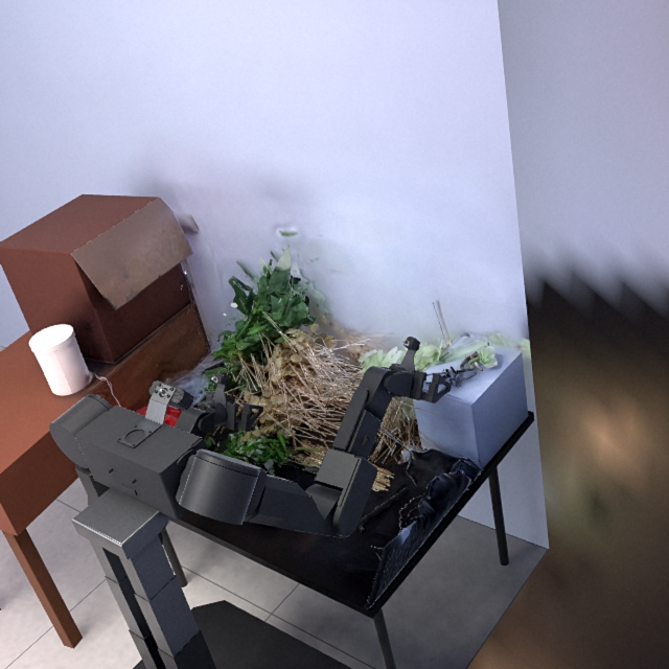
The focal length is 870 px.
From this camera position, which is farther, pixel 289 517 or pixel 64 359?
pixel 64 359

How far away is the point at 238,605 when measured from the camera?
264.2 centimetres

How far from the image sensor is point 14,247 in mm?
2519

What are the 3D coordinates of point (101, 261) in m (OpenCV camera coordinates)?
(-0.659, -0.206, 2.458)

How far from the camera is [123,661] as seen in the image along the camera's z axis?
8.360 ft

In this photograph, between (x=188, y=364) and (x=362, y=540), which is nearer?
(x=362, y=540)

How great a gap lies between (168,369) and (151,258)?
14.92 inches

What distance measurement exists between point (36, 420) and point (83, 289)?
1.278ft

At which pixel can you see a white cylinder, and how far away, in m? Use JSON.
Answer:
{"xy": [68, 363], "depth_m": 2.449}

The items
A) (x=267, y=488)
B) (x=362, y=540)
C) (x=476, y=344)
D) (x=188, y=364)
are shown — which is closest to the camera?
(x=267, y=488)

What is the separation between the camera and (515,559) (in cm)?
258.2

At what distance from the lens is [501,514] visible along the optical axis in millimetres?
2467

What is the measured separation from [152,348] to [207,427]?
65.7 centimetres

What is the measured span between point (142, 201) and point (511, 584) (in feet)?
5.174

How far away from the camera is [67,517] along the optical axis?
3.159 metres

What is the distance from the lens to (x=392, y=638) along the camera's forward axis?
2430mm

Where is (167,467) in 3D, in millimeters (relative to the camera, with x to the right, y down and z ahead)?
(-301, 240, 1564)

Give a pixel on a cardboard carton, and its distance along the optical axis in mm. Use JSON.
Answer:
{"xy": [121, 249], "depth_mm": 2512}

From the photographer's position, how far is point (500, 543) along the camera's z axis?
252.3cm
